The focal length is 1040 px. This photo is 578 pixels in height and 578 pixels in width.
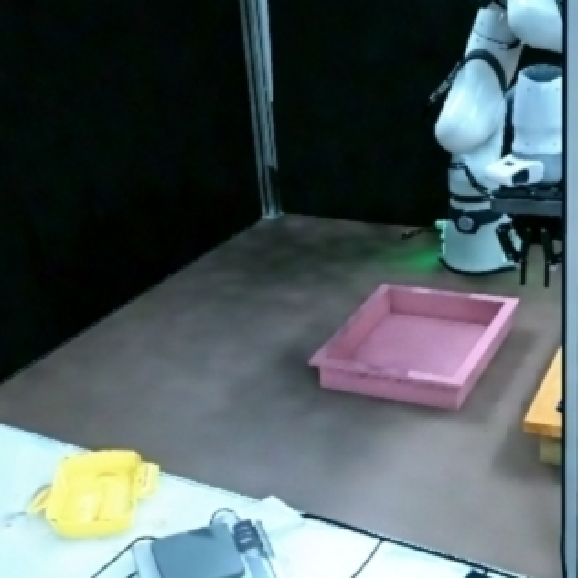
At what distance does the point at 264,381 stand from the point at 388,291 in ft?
1.21

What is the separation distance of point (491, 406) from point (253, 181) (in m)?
1.17

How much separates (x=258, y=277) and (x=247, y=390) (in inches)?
21.58

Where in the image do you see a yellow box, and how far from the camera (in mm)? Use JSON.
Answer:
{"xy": [52, 502], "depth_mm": 1648}

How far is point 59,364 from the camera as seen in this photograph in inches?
85.00

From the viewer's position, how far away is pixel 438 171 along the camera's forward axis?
2618mm

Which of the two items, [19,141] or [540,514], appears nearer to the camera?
[540,514]

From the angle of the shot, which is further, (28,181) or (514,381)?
(28,181)

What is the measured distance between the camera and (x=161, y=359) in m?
2.14

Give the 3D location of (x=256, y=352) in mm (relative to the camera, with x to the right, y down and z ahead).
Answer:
(-66, 128, 2134)

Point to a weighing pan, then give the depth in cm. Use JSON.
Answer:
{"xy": [183, 571], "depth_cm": 145.2}

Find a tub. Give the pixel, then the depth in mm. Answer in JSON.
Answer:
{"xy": [408, 348], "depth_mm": 2082}

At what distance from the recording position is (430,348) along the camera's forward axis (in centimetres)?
207.4

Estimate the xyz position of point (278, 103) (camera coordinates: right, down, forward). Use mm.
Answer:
(-27, -497, 2783)

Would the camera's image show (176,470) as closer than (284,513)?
No

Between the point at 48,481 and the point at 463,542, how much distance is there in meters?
0.70

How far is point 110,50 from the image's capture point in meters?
2.28

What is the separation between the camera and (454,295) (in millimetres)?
2157

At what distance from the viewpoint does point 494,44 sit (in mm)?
2157

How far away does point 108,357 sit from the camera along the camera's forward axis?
7.120ft
